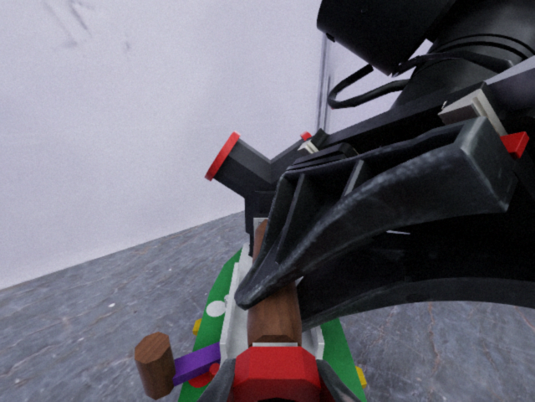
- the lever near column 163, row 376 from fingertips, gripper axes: 0.063 metres left, 0.043 metres down and 0.019 metres forward
